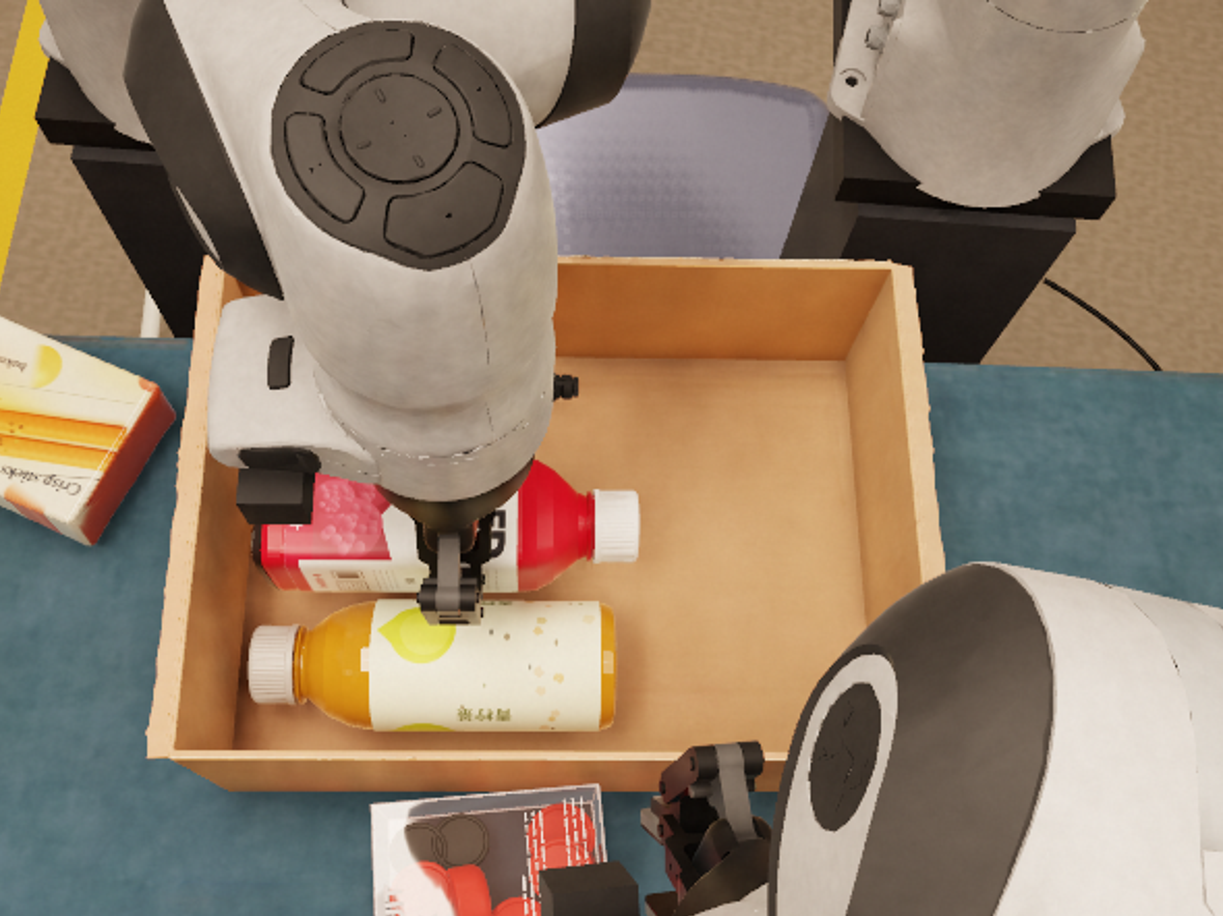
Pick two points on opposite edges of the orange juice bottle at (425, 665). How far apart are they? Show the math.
True size ≈ 16.4 cm
Edge pixels: (292, 665), (617, 665)
Size in pixels = 617 - 292 = 325 px
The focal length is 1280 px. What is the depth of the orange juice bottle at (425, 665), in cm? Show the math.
Distance from the camera = focal length × true size / size in pixels = 1280 × 16.4 / 325 = 64.6 cm
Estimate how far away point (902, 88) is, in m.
0.758
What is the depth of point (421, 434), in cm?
43.6
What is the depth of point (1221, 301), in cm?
162.5
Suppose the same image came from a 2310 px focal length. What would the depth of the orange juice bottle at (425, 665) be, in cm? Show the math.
Distance from the camera = focal length × true size / size in pixels = 2310 × 16.4 / 325 = 116.6 cm
